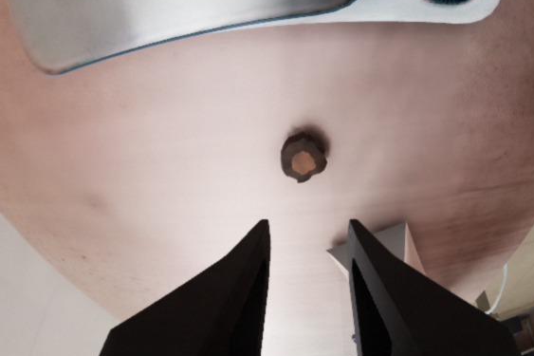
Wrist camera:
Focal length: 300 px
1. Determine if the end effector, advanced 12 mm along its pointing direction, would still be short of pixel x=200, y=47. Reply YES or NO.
YES
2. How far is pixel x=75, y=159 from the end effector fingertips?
149 mm
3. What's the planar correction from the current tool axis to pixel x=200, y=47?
43 mm to the left, 66 mm up
